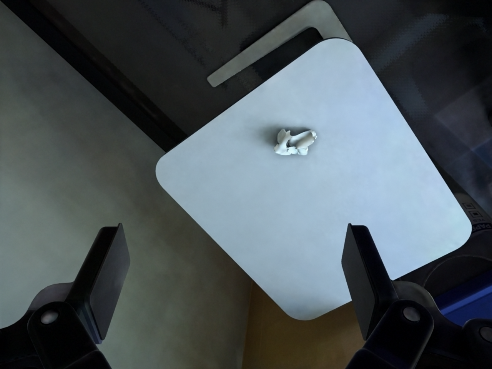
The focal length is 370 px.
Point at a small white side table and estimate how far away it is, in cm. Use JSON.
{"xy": [243, 201], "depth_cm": 60.1}
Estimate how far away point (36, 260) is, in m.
0.63
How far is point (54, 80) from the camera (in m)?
0.96
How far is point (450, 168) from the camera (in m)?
1.20
